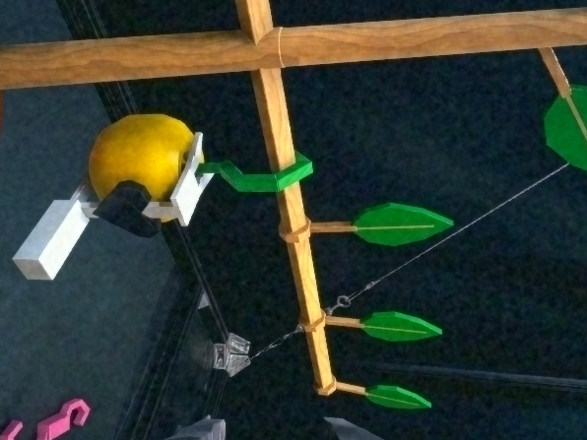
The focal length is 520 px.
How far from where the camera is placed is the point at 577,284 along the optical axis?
1.882 feet

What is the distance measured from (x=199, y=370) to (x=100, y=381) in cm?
24.7

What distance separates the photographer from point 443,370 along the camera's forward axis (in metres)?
0.70

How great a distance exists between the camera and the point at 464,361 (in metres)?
0.70

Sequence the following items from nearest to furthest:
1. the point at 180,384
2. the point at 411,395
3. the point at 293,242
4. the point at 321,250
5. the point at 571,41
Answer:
the point at 571,41 < the point at 293,242 < the point at 411,395 < the point at 321,250 < the point at 180,384

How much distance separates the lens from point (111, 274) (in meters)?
0.48

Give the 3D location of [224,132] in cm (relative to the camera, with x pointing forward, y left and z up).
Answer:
(49.9, 6.8, 8.5)

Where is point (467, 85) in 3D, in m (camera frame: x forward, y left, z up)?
(0.426, -0.141, 0.110)

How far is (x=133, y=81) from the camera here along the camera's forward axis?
0.48 m

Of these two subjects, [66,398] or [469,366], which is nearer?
[66,398]

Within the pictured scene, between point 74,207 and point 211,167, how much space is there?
0.06 meters

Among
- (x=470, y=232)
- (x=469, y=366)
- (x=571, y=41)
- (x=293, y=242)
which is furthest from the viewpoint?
(x=469, y=366)

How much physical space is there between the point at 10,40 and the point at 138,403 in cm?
37.0

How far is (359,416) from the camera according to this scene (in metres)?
0.69

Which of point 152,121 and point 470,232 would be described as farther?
point 470,232

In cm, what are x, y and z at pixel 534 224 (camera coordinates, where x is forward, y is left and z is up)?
(52.2, -23.8, -0.5)

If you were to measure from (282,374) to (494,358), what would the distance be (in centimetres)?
29.3

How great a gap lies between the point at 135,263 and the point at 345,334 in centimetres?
32.3

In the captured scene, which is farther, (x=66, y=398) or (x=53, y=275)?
(x=66, y=398)

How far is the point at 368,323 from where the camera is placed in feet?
0.90

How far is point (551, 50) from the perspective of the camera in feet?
0.52

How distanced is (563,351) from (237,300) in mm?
422

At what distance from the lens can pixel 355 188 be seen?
20.63 inches
